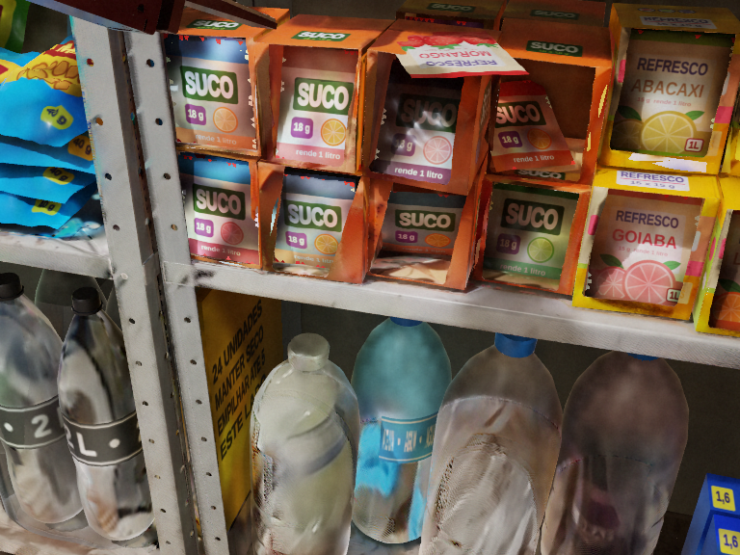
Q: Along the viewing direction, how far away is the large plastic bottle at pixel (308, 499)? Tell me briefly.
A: Close to 94.1 cm.
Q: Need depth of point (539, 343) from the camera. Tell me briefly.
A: 109.6 cm or so.
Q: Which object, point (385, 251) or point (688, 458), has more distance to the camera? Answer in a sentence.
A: That would be point (688, 458).
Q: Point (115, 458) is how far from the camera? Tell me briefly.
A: 93.4 cm.
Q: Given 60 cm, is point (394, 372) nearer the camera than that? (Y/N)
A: N
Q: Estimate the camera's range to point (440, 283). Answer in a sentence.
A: That's 74.1 cm.
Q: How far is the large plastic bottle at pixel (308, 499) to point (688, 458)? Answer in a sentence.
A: That's roughly 52.8 cm.
